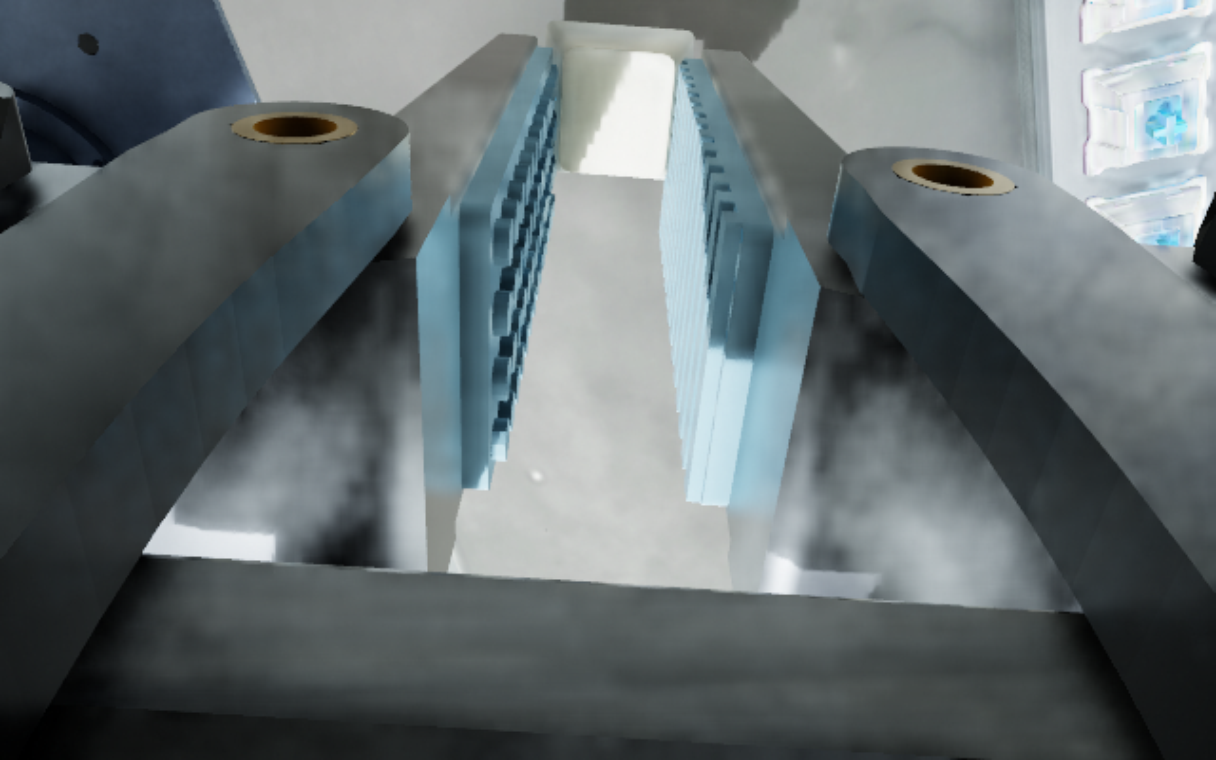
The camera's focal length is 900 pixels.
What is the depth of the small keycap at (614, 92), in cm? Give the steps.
Physical size ≈ 1.8 cm
Endpoints: (609, 174), (620, 24)
Size in the image = √((620 - 609)² + (174 - 24)²) = 150 px
Depth = focal length · physical size / size in the image = 900 · 1.8 / 150 = 10.8 cm
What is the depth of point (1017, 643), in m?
0.024
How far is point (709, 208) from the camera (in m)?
0.065
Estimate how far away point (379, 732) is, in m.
0.020
